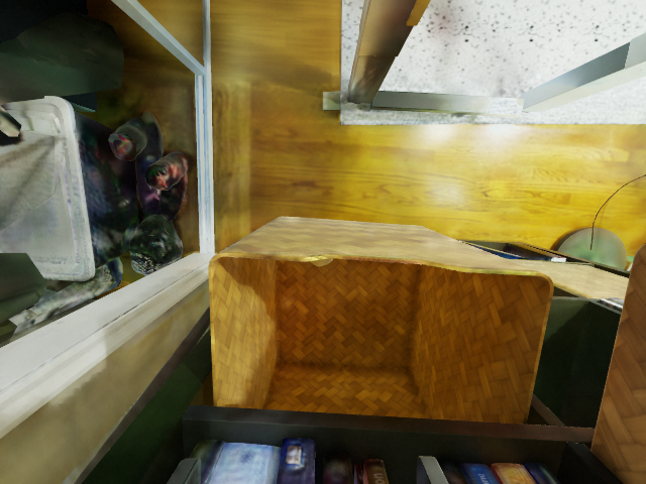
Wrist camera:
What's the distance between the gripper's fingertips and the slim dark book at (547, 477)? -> around 247 millimeters
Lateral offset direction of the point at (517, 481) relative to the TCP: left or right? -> right
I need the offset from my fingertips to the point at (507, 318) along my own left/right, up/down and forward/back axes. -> 202 millimeters to the right, 11 millimeters up, 175 millimeters forward
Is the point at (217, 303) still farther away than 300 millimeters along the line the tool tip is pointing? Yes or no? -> no
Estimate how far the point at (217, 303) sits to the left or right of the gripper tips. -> 94 millimeters to the left
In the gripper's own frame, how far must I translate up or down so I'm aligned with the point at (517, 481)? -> 107 millimeters down
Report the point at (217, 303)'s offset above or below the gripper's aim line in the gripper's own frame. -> 35 millimeters up
